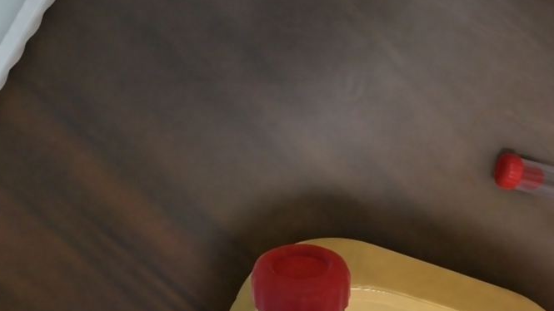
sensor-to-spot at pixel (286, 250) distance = 10 centimeters.
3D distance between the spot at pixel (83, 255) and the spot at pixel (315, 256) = 22 centimeters.
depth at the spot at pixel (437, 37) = 27 centimeters.
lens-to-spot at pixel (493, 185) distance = 29 centimeters.
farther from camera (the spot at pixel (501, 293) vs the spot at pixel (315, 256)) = The spot at pixel (501, 293).
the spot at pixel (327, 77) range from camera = 27 centimeters.
